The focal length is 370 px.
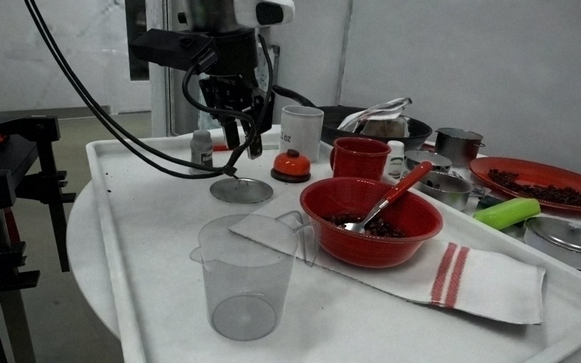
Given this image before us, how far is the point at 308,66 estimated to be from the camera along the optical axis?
4.735 feet

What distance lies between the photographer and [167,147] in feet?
2.340

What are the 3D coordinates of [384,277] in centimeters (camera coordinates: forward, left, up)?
(40.0, -10.2, -10.3)

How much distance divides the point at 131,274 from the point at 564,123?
98.7 cm

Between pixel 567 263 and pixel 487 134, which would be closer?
pixel 567 263

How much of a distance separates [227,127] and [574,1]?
84.2cm

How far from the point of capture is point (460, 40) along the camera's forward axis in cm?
101.7

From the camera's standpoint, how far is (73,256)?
1.306 ft

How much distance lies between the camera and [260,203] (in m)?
0.546

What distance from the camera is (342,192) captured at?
0.505 metres

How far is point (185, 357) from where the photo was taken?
11.29 inches

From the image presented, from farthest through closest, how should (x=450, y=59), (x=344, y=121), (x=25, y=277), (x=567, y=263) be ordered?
(x=450, y=59), (x=344, y=121), (x=567, y=263), (x=25, y=277)

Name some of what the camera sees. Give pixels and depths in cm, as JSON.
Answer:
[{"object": "red handled spoon", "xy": [408, 181], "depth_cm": 48.3}, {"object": "clear measuring cup", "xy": [244, 248], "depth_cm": 34.6}]

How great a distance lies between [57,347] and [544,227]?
1.320 metres

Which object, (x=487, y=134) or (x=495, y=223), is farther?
(x=487, y=134)

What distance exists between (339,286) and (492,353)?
0.144 metres

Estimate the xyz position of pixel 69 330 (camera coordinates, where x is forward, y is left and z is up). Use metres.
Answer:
(1.209, 0.718, -0.486)

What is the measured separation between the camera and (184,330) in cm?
31.1
